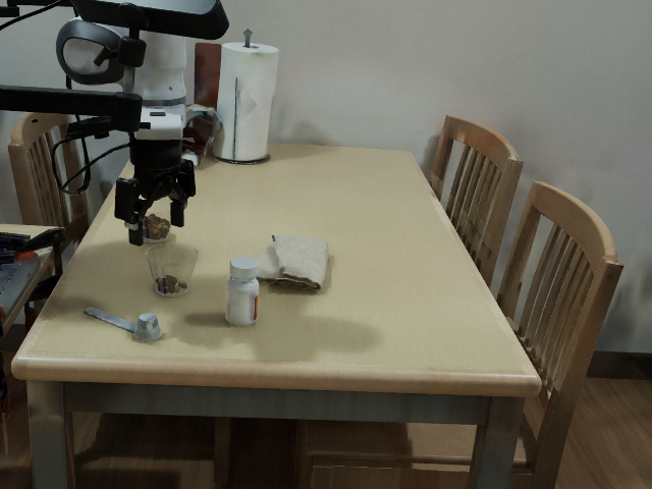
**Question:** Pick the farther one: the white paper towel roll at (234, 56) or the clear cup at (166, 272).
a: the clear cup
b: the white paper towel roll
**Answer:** b

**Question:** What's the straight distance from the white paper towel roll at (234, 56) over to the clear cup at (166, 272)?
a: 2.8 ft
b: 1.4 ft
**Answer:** a

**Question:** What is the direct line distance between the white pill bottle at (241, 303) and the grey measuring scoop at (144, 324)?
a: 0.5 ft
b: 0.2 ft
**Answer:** a

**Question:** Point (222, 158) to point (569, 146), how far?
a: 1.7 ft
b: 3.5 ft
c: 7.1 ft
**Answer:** b

